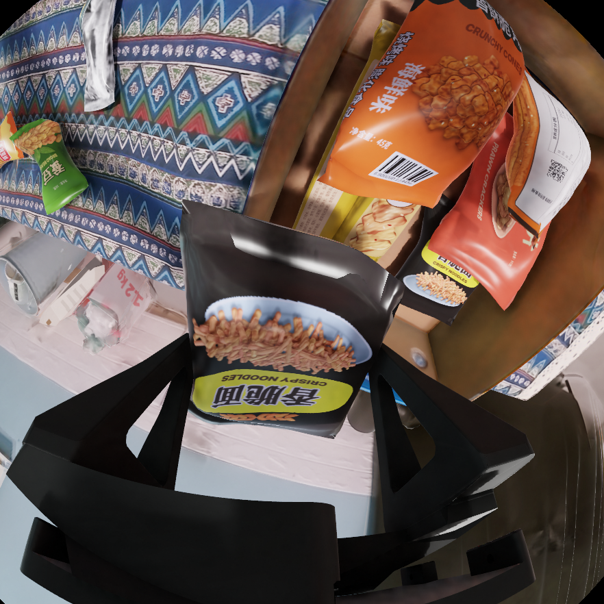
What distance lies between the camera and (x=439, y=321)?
1.005ft

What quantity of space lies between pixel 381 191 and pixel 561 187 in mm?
122

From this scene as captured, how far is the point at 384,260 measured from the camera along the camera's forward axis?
10.56 inches

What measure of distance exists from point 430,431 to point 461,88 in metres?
0.154

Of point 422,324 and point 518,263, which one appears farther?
point 422,324

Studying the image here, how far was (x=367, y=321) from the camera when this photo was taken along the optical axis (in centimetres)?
9.7

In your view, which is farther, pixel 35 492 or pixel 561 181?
pixel 561 181

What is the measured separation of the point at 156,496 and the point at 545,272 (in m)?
0.278

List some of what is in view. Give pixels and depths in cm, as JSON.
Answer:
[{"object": "green snack bag", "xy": [60, 190], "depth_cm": 22.9}, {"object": "silver foil snack packet", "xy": [98, 88], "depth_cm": 16.7}, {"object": "bucket", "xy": [23, 266], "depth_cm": 54.9}, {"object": "black snack bag", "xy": [290, 346], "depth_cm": 8.8}]

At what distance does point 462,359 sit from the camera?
247 mm

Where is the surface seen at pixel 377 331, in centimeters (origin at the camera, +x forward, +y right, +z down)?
(9.9, 2.8, 1.1)

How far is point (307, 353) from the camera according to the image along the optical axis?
0.091m

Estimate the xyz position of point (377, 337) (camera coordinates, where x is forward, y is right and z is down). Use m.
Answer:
(0.100, 0.028, 0.013)

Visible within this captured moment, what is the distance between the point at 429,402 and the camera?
2.74 inches

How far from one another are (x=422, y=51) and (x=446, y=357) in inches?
10.87

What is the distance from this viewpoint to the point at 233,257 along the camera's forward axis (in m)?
0.092

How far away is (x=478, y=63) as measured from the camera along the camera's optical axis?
82mm

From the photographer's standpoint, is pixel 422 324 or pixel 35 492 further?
pixel 422 324
